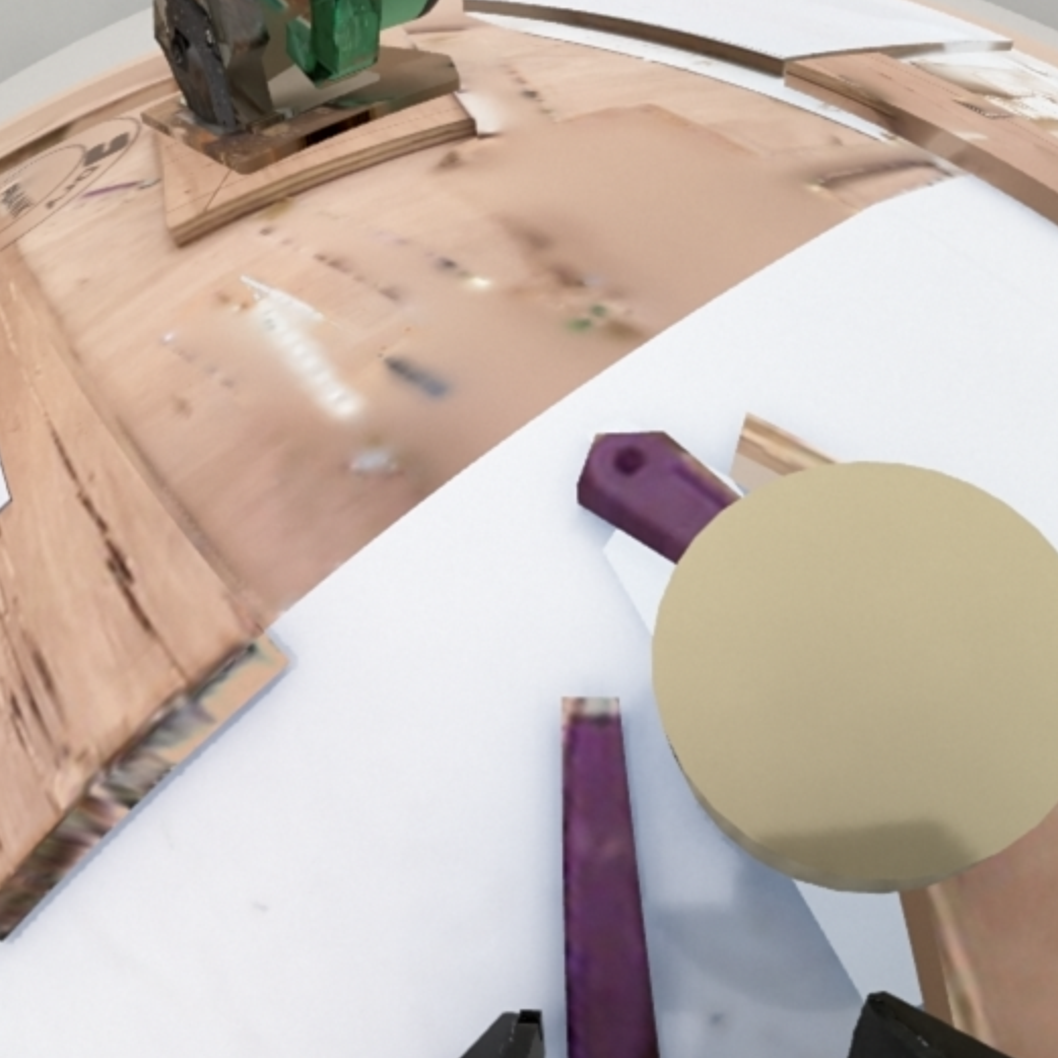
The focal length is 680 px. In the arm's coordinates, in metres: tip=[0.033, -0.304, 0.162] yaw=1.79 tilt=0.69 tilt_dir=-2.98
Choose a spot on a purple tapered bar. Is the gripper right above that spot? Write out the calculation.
Purple tapered bar: at (604, 945)
Where the gripper would land: (657, 1007)
Offset right in the image ≈ -0.012 m
Offset up in the image ≈ 0.015 m
Image right, in the arm's axes = (cos(yaw), sin(yaw)) = (cos(1.79), sin(1.79)) = (-0.217, 0.976)
Image up, in the arm's axes = (-sin(yaw), cos(yaw)) = (-0.976, -0.217)
Move = offset right * image right + offset up * image up = -0.012 * (-0.217, 0.976) + 0.015 * (-0.976, -0.217) = (-0.012, -0.015) m
New position = tip + move = (0.033, -0.304) + (-0.012, -0.015) = (0.021, -0.319) m
Distance to move = sqrt((-0.012)^2 + (-0.015)^2) = 0.019 m
Lined up (within 0.02 m)? 0.019 < 0.02, so yes
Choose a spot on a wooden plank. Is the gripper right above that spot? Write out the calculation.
Wooden plank: at (39, 660)
Where the gripper would land: (657, 1007)
Offset right in the image ≈ -0.179 m
Offset up in the image ≈ 0.067 m
Image right, in the arm's axes = (cos(yaw), sin(yaw)) = (cos(1.79), sin(1.79)) = (-0.217, 0.976)
Image up, in the arm's axes = (-sin(yaw), cos(yaw)) = (-0.976, -0.217)
Move = offset right * image right + offset up * image up = -0.179 * (-0.217, 0.976) + 0.067 * (-0.976, -0.217) = (-0.027, -0.189) m
New position = tip + move = (0.033, -0.304) + (-0.027, -0.189) = (0.006, -0.493) m
Distance to move = sqrt((-0.027)^2 + (-0.189)^2) = 0.191 m
Lined up (within 0.02 m)? 0.191 >= 0.02, so no
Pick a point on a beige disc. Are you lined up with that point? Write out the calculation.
Beige disc: at (807, 646)
Where the gripper would land: (657, 1007)
Offset right in the image ≈ 0.028 m
Offset up in the image ≈ 0.073 m
Image right, in the arm's axes = (cos(yaw), sin(yaw)) = (cos(1.79), sin(1.79)) = (-0.217, 0.976)
Image up, in the arm's axes = (-sin(yaw), cos(yaw)) = (-0.976, -0.217)
Move = offset right * image right + offset up * image up = 0.028 * (-0.217, 0.976) + 0.073 * (-0.976, -0.217) = (-0.077, 0.011) m
New position = tip + move = (0.033, -0.304) + (-0.077, 0.011) = (-0.044, -0.293) m
Distance to move = sqrt((-0.077)^2 + 0.011^2) = 0.078 m
Lined up (within 0.02 m)? 0.078 >= 0.02, so no
